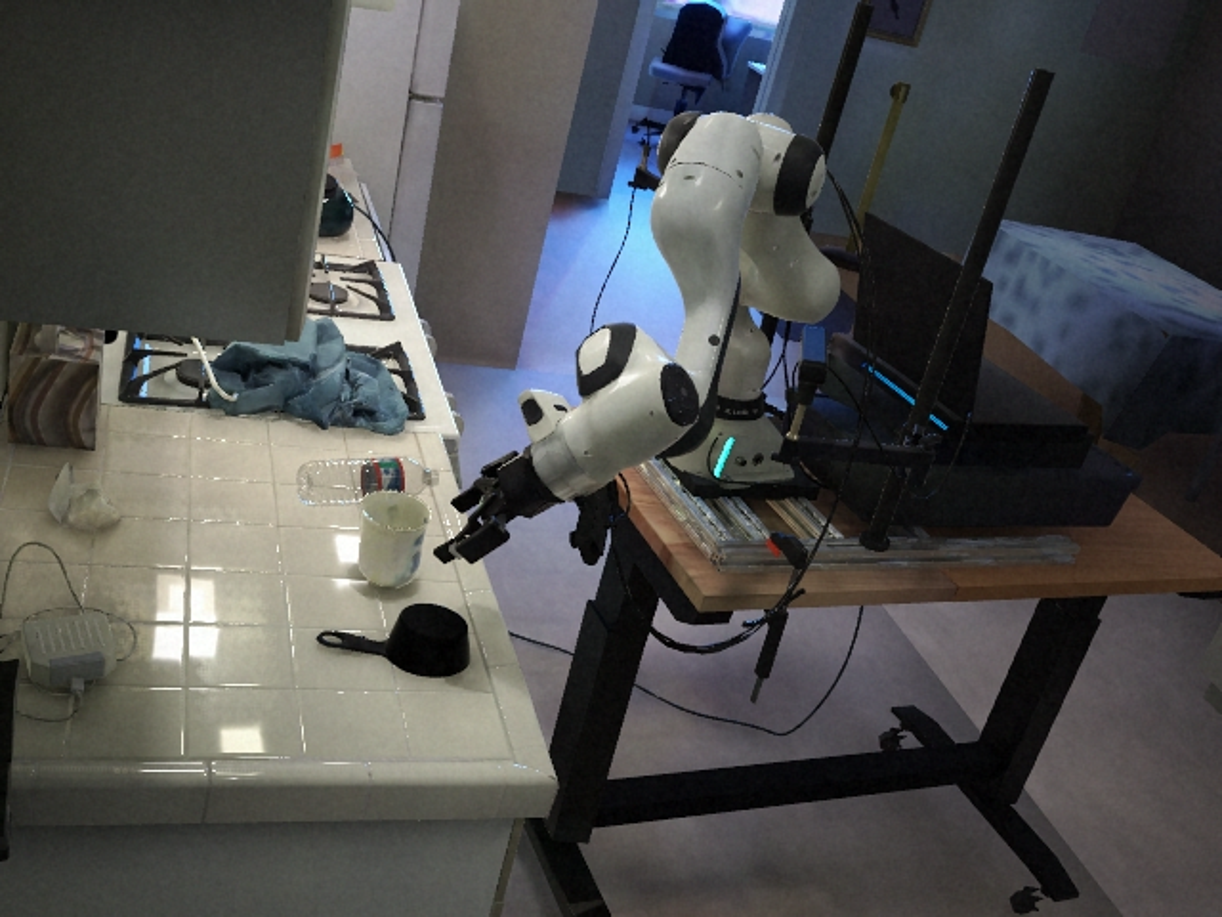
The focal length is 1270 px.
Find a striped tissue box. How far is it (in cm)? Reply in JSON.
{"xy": [44, 390], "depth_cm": 163.6}
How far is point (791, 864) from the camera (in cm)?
265.7
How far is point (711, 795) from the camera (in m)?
2.461
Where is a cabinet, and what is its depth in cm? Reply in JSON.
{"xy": [323, 121], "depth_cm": 96.4}
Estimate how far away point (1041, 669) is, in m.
2.669
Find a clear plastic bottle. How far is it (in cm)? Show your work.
Position in the image: (342, 486)
Edge pixels: (298, 484), (438, 478)
Size in the image = √((438 − 298)² + (484 − 478)²) = 140 px
Physical size ≈ 19.3 cm
Depth = focal length × physical size / size in the image = 1270 × 19.3 / 140 = 175.1 cm
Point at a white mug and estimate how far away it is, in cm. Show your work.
Position in the image: (409, 520)
Edge pixels: (390, 590), (397, 491)
Size in the image = √((397 − 390)² + (590 − 491)²) = 99 px
Physical size ≈ 12.5 cm
Depth = focal length × physical size / size in the image = 1270 × 12.5 / 99 = 160.4 cm
